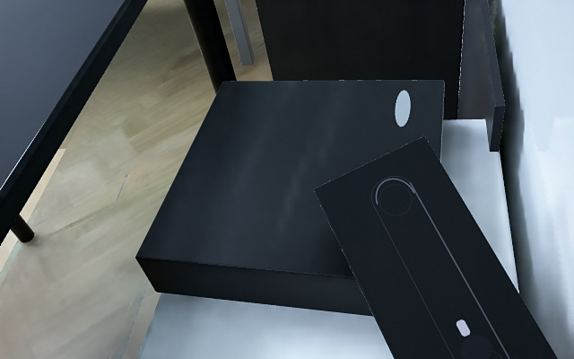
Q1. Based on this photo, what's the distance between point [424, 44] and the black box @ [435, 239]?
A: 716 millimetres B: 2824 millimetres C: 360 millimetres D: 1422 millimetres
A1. A

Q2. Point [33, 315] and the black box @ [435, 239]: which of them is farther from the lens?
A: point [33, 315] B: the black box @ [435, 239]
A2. A

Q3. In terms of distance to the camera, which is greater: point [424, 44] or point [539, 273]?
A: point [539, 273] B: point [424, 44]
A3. B

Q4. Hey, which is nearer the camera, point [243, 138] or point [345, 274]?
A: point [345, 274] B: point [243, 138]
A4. A

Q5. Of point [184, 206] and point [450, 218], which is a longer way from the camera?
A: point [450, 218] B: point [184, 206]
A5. B

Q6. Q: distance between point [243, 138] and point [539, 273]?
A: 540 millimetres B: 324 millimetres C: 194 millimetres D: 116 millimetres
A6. B

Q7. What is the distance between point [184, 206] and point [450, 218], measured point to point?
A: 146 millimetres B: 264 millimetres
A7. B

